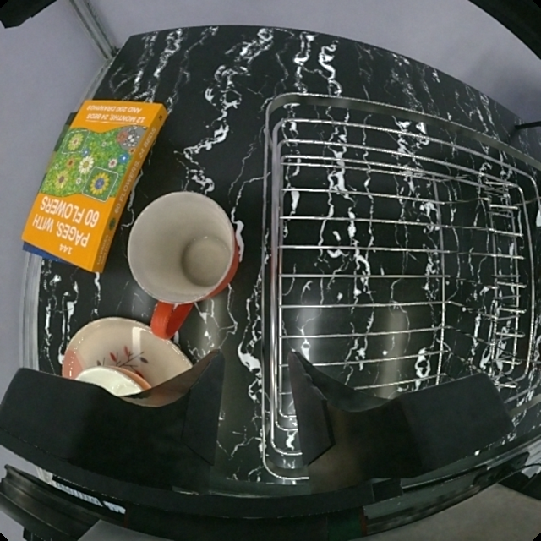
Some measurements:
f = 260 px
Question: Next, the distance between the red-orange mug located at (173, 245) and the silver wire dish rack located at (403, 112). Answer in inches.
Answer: 10.1 inches

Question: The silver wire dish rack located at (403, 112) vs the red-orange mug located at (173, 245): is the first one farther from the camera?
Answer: nope

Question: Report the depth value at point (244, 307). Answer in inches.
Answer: 10.8 inches

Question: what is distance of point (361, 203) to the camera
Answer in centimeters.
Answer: 28.8 centimeters

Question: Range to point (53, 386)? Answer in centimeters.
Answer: 2.8 centimeters

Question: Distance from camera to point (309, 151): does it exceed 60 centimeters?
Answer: nope

